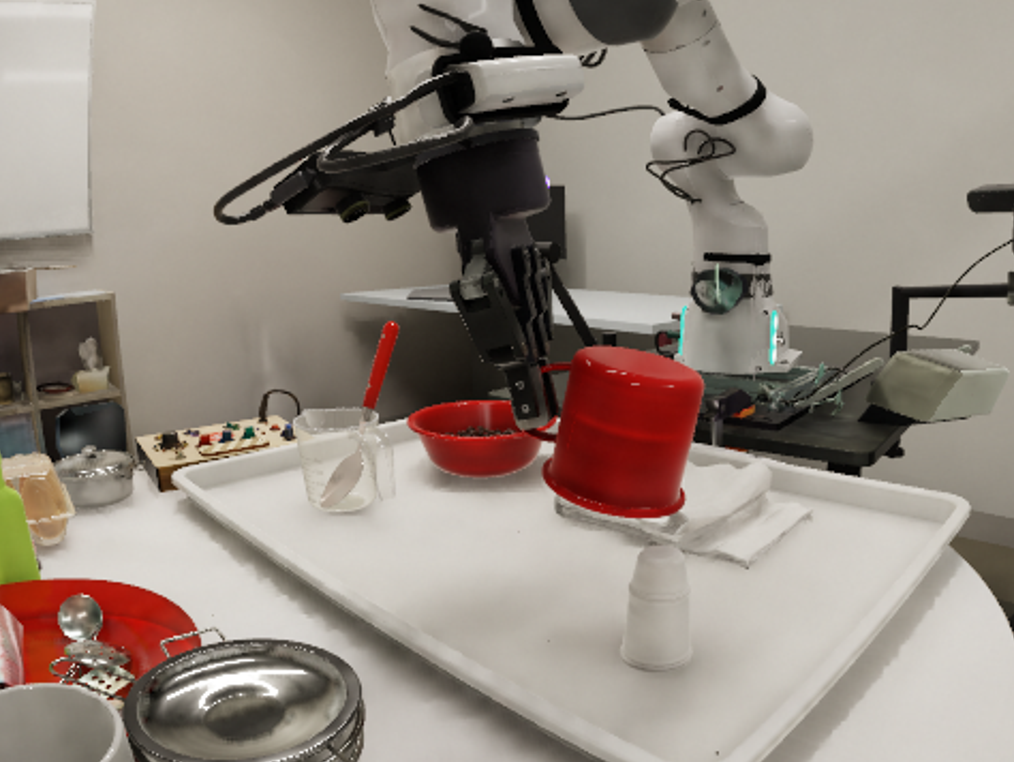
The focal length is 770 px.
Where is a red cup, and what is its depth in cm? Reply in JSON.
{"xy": [627, 409], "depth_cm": 42.2}
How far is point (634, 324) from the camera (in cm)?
217.9
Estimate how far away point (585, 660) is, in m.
0.447
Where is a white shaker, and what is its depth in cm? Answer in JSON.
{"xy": [659, 623], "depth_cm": 42.8}
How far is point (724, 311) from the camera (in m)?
1.062
